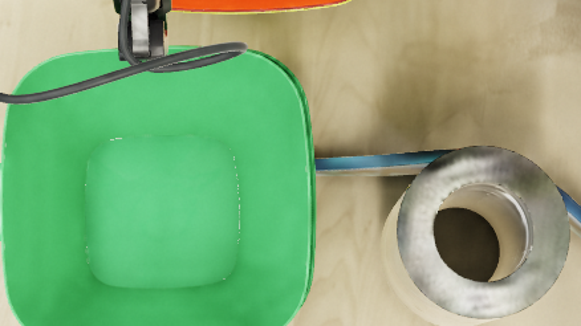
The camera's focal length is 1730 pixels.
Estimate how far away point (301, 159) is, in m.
1.122
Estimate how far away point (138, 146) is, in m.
1.187
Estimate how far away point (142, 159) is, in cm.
118.5
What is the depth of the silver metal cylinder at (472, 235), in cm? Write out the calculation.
Actual size ≈ 10.7 cm
Opposite edges: (445, 153), (500, 317)
Size in pixels = √((500 - 445)² + (317 - 153)²) = 173 px
Distance from the camera = focal length · actual size / size in pixels = 1730 · 10.7 / 173 = 107.0 cm
